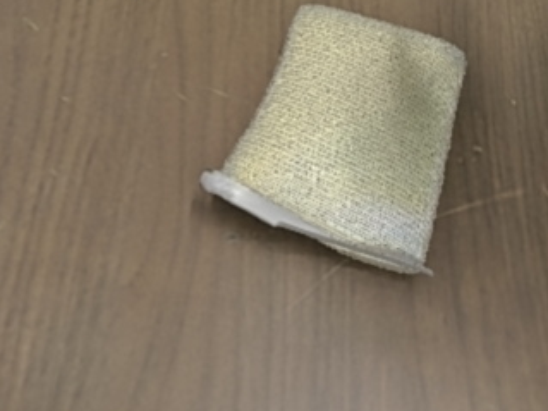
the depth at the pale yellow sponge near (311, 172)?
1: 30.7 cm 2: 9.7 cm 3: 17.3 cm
1
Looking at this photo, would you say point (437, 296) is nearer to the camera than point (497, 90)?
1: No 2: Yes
2
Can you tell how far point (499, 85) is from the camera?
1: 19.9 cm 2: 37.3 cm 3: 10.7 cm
2
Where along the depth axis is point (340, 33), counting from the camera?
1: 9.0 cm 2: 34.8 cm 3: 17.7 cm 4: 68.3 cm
2
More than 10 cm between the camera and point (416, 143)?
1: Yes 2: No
1
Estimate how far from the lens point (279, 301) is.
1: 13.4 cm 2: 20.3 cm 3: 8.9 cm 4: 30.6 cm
4
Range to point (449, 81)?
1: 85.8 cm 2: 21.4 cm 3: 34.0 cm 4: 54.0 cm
3
